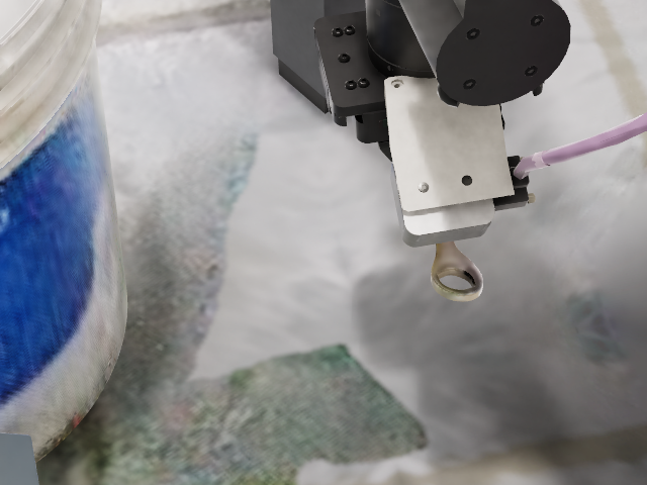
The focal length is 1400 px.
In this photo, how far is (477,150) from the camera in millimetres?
638

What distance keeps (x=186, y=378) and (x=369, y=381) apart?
109mm

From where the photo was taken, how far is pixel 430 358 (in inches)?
33.07

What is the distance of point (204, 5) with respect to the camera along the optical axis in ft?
3.374

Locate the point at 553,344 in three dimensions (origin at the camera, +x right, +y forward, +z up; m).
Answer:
(0.139, 0.845, -0.061)

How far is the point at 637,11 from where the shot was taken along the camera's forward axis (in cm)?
101.9

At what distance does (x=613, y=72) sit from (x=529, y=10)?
46.0cm

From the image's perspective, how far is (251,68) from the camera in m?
0.989

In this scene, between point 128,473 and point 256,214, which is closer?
point 128,473

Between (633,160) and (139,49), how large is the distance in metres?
0.355

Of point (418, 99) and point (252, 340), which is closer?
point (418, 99)

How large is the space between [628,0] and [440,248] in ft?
1.272

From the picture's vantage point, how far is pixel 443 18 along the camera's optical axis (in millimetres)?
543

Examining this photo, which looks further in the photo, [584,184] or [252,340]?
[584,184]

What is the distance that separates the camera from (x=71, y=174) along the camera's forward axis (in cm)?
67.3

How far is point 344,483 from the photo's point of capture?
79.0cm

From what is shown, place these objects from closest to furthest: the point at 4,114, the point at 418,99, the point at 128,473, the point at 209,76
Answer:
1. the point at 4,114
2. the point at 418,99
3. the point at 128,473
4. the point at 209,76

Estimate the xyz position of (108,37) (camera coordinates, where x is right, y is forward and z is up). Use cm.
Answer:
(-15.5, 100.9, 14.7)

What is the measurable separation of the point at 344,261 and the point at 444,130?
0.256 metres

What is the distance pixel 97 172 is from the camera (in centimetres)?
71.6

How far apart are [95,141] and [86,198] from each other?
0.094 ft

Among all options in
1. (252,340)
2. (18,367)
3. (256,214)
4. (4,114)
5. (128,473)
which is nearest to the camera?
(4,114)

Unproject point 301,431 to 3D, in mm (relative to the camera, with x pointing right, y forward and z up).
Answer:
(-13, 810, -110)
